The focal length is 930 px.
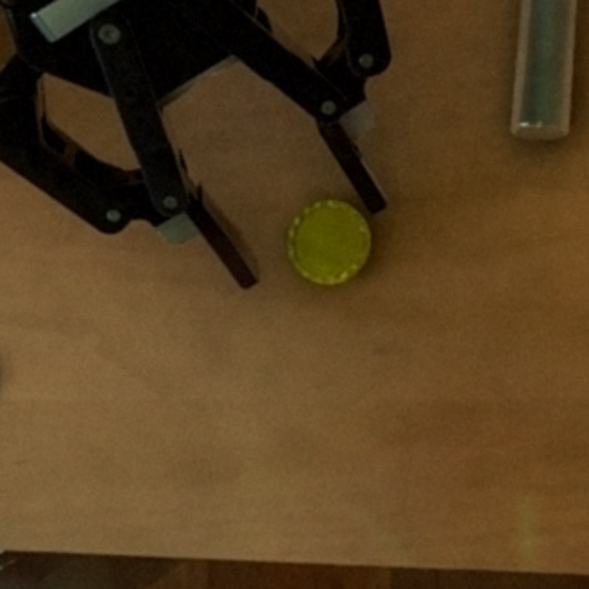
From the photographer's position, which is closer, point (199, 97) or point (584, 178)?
point (584, 178)

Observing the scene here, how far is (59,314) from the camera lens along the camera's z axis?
390 mm

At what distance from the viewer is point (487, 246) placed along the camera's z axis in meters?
0.342

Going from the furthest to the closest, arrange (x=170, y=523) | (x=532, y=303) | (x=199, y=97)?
(x=199, y=97), (x=170, y=523), (x=532, y=303)

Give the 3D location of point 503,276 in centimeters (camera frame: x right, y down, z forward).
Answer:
(7.8, -0.7, 33.9)

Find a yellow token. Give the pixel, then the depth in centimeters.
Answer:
[341,246], 35.4 centimeters

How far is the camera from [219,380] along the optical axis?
366 millimetres

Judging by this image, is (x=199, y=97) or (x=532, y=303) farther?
(x=199, y=97)

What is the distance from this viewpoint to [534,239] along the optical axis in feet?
1.107

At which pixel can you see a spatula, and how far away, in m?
(539, 115), 0.321 m

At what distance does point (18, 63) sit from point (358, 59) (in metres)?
0.104

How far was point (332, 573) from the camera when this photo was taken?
3.566ft

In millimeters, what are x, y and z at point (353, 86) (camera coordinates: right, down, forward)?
(19, -67, 302)

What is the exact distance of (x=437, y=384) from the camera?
1.116ft

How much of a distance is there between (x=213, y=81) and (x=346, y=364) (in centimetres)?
12.9

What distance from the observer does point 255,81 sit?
14.96 inches

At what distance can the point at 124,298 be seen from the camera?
0.383 metres

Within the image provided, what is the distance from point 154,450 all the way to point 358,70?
169 mm

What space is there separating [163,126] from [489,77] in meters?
0.131
